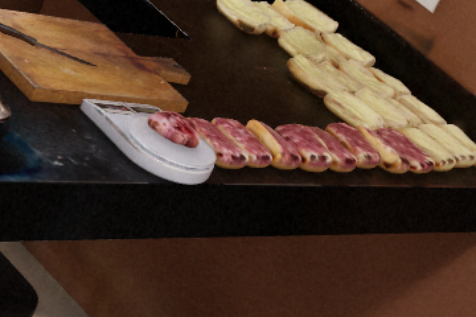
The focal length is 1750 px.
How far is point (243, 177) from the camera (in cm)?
291.3
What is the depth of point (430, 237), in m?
3.65
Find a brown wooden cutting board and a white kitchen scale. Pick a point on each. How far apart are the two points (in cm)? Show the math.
Brown wooden cutting board: at (62, 86), depth ≈ 283.0 cm
White kitchen scale: at (122, 116), depth ≈ 282.2 cm
Difference across the image ≈ 10.9 cm
Depth difference = 283.0 - 282.2 = 0.8 cm
Total distance = √(difference across the image² + depth difference²) = √(10.9² + 0.8²) = 10.9 cm
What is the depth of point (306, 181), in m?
3.02
